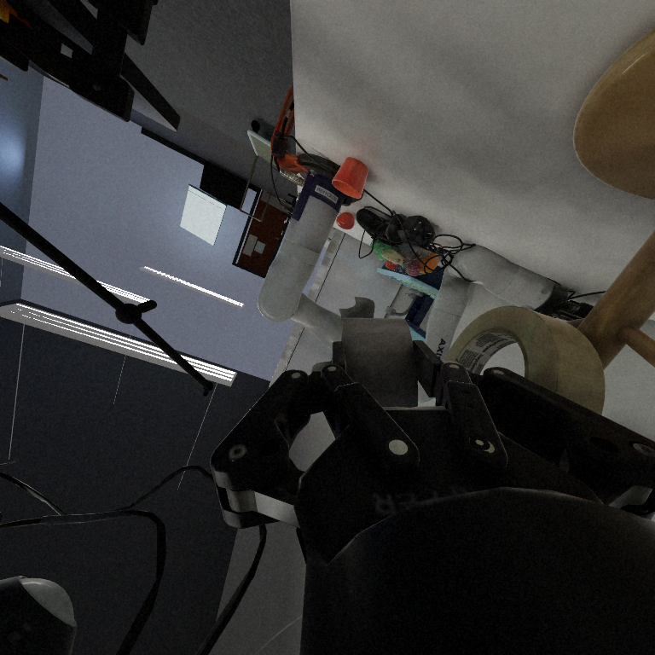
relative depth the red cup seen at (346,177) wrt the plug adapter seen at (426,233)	-12 cm.
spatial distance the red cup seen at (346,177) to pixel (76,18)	31 cm.
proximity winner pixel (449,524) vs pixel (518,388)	Pixel (449,524).
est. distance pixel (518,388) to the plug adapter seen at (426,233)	49 cm.
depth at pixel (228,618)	13 cm.
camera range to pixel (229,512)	7 cm.
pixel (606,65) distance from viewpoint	14 cm.
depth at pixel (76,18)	18 cm.
